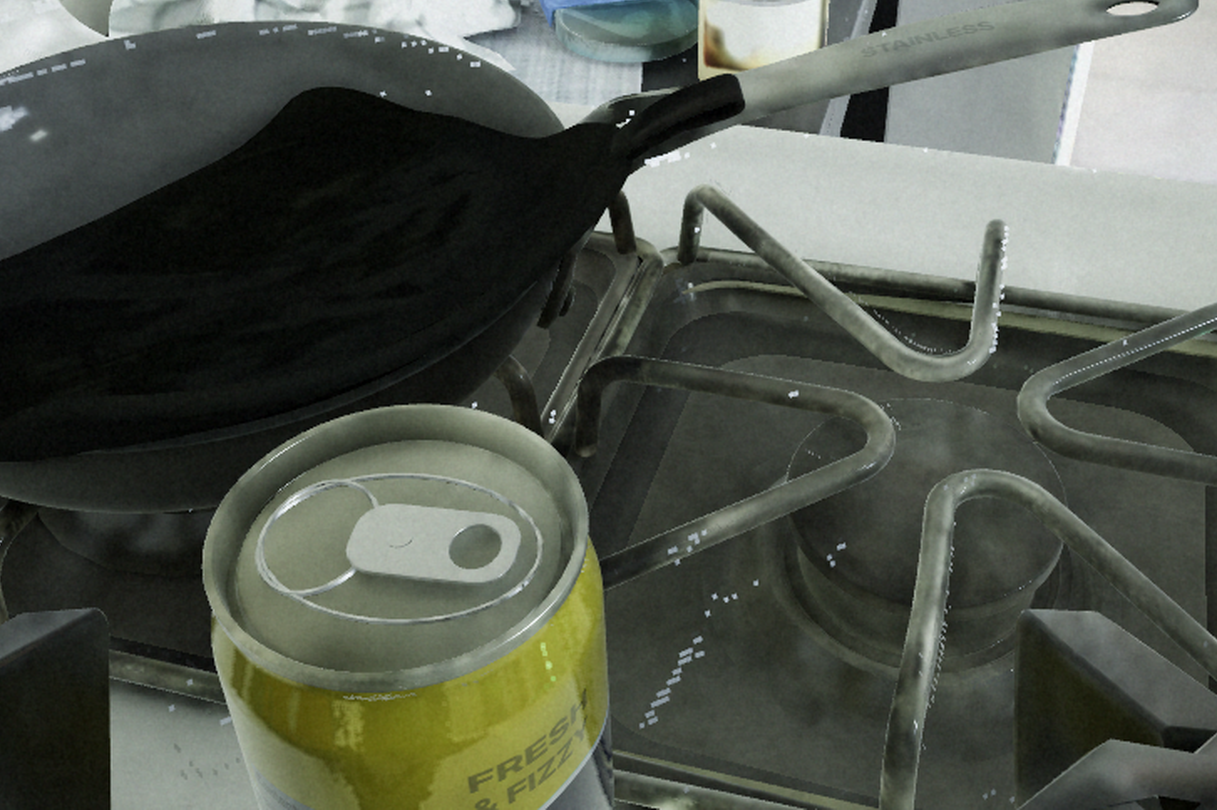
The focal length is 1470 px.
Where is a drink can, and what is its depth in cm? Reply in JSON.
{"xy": [342, 623], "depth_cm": 19.7}
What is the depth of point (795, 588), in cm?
40.9
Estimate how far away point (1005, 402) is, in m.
0.483
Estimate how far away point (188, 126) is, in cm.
48.0
